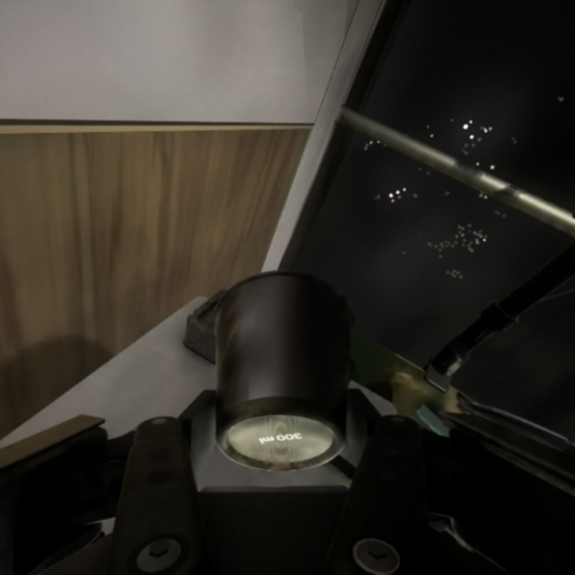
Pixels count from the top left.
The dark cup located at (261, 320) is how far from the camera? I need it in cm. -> 12.5
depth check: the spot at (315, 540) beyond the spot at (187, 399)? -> No.
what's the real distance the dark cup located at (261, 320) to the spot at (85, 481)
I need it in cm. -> 7.1
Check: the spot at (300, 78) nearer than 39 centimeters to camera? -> No.
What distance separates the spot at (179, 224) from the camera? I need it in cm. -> 46.5
